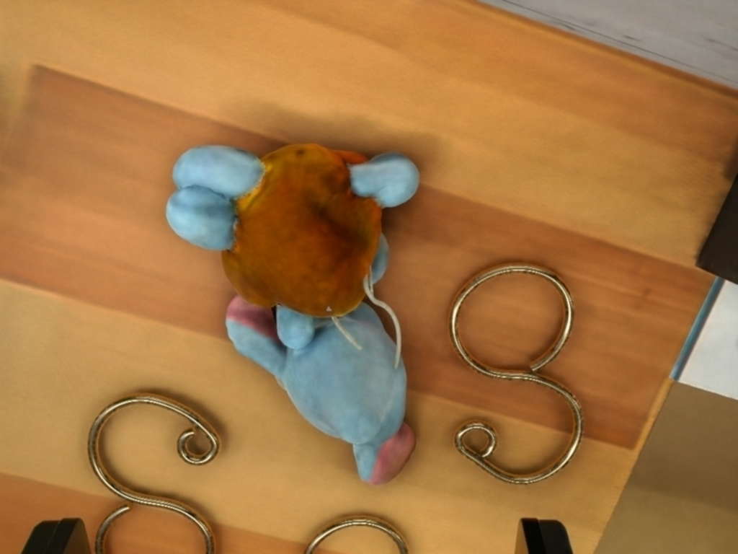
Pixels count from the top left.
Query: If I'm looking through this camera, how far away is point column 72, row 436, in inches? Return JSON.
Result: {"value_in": 8.9}
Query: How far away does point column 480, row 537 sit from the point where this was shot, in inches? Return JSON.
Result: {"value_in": 9.7}
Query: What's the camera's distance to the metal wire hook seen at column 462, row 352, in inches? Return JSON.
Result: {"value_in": 8.8}
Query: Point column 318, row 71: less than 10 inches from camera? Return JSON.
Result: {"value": true}
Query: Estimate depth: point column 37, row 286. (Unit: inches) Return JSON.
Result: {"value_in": 8.4}
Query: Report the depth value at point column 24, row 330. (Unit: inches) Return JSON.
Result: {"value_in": 8.6}
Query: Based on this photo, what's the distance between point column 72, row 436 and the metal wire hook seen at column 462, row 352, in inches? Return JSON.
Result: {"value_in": 4.7}
